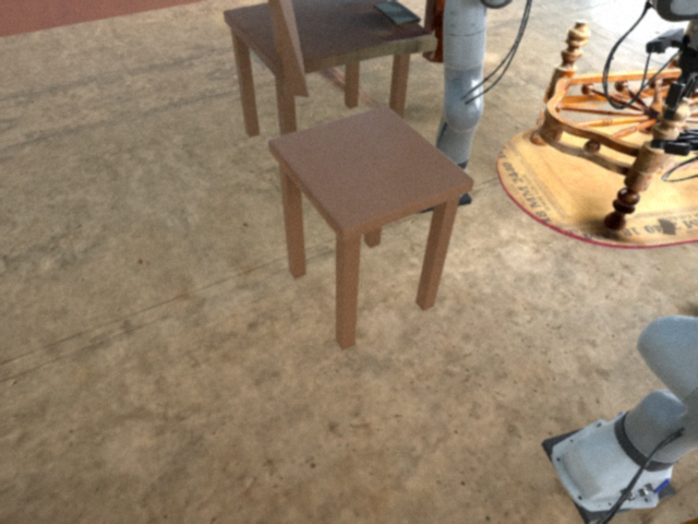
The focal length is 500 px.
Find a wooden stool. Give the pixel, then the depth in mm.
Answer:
[380, 152], 1084 mm

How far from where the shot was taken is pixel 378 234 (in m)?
1.47

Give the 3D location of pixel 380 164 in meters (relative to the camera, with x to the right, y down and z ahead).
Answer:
(0.066, -0.207, 1.054)

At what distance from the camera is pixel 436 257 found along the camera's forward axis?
1.19 meters

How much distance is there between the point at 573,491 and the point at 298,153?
2.952 feet

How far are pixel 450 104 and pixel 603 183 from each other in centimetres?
70.9

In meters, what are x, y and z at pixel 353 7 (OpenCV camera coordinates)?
(0.016, -0.842, 1.644)

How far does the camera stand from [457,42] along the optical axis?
1273mm

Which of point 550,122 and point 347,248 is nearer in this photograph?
point 347,248

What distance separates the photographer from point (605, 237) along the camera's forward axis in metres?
1.52

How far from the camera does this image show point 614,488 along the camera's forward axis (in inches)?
37.79

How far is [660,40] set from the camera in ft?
3.83

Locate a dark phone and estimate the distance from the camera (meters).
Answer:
[401,12], 1.557 meters

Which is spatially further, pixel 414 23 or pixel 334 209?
pixel 414 23

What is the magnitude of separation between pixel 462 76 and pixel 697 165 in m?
0.74

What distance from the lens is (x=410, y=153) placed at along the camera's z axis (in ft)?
3.56

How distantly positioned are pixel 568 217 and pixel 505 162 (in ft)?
1.06

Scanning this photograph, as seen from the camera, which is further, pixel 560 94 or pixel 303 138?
pixel 560 94

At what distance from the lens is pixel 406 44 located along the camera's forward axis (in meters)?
1.51
